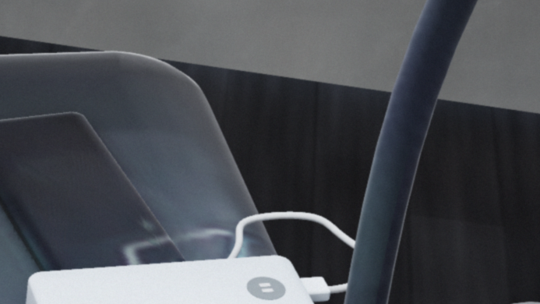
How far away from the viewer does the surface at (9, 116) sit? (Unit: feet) approximately 4.3 ft
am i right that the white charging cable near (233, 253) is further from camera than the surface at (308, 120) no
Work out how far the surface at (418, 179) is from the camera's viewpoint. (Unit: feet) approximately 7.0 ft
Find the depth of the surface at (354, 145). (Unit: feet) approximately 7.1 ft
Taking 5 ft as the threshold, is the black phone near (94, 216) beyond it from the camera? no
